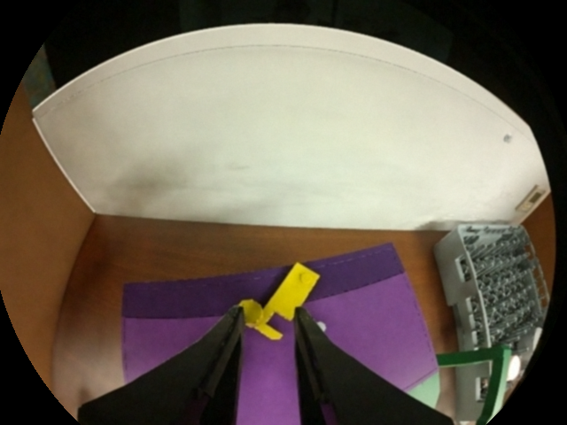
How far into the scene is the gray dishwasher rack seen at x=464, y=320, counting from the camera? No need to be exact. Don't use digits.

twenty-seven centimetres

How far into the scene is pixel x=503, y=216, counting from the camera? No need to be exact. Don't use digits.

forty centimetres

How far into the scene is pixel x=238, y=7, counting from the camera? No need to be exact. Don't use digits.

sixteen centimetres

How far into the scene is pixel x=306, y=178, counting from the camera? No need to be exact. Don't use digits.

thirty-four centimetres

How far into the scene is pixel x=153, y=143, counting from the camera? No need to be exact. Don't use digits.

twenty-eight centimetres

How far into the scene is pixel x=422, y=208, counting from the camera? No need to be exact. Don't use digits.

thirty-nine centimetres

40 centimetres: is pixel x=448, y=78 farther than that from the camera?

no

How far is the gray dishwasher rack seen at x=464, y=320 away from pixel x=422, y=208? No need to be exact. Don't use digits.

twenty-eight centimetres

